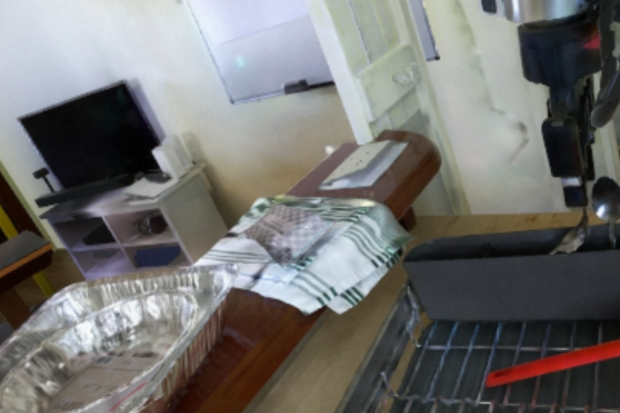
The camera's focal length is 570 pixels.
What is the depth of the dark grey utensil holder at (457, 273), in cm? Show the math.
Actual size ≈ 11.2 cm
Edge pixels: (535, 230), (535, 320)
Apparent size = 320 - 230 = 90 px
Depth = focal length · actual size / apparent size = 570 · 11.2 / 90 = 70.9 cm
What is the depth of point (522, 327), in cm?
70.5
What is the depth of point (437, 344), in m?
0.758
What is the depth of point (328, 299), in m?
0.734
